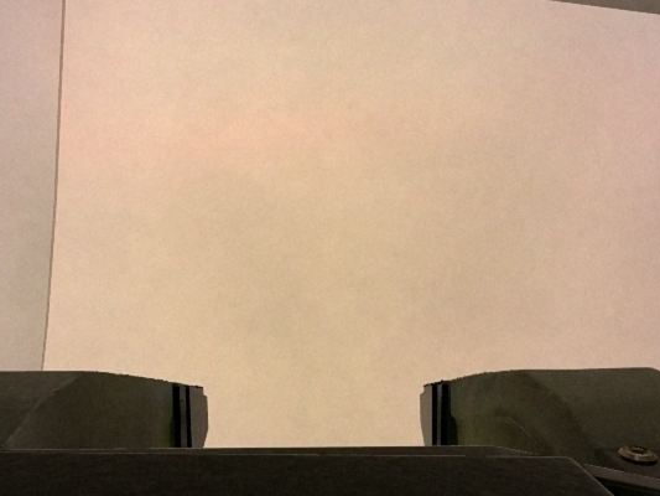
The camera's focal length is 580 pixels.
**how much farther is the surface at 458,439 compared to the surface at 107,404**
The surface at 458,439 sits 1.1 in further back.

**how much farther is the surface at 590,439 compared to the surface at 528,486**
The surface at 590,439 sits 1.8 in further back.

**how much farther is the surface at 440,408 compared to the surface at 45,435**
The surface at 440,408 sits 1.9 in further back.

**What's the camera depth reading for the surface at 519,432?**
3.4 in or so.

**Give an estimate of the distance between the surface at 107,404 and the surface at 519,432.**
approx 2.5 in

